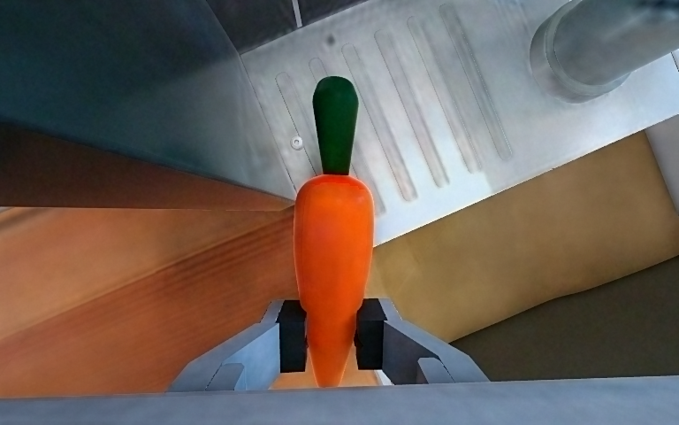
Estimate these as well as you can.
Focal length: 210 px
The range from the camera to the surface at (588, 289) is 20.8 cm.
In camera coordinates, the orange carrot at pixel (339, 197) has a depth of 6.2 cm.
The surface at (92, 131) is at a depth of 1.4 cm.
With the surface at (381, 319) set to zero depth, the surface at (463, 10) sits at 3.8 cm.
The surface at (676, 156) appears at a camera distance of 19.0 cm.
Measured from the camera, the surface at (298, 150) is 10.4 cm away.
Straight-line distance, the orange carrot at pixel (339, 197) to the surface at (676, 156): 33.8 cm.
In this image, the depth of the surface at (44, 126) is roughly 1.2 cm.
